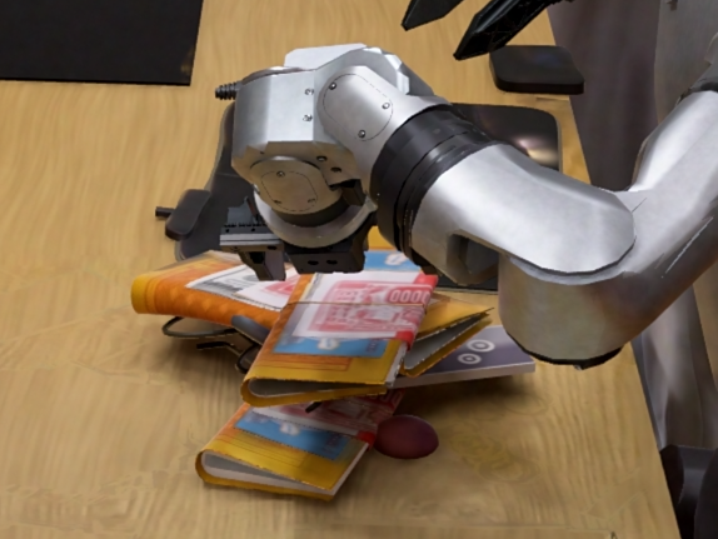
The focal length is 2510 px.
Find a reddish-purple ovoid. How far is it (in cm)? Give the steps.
Position in the image: (394, 442)
Opposite edges: (375, 437), (437, 437)
Span in the image = 437 − 375 = 62 px
Real span ≈ 3.6 cm
Depth = focal length × real span / span in the image = 2510 × 3.6 / 62 = 145.7 cm
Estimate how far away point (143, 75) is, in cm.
200.7
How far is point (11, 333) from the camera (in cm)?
157.1
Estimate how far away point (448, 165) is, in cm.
114.9
